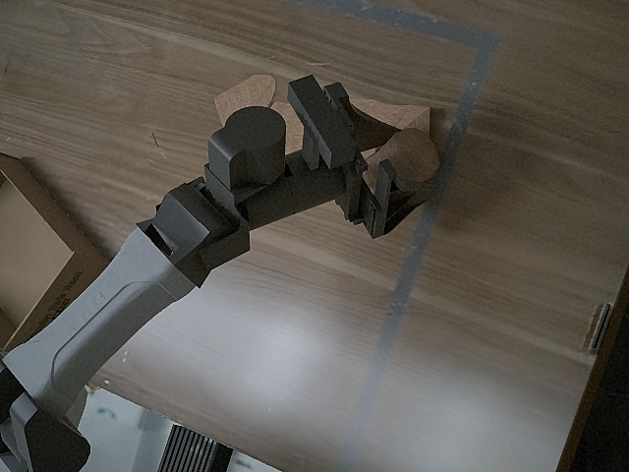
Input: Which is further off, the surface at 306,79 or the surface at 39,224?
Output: The surface at 39,224.
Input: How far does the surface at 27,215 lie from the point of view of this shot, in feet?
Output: Roughly 7.6ft.
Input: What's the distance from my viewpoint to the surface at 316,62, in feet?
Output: Roughly 7.0ft.
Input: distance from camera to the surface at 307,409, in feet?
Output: Roughly 6.7ft.
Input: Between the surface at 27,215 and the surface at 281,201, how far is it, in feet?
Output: Roughly 1.7ft.
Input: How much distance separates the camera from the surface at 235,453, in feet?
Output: Roughly 9.0ft.
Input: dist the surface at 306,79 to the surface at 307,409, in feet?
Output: Roughly 1.2ft.
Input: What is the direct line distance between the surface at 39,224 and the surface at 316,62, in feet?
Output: Roughly 1.3ft.
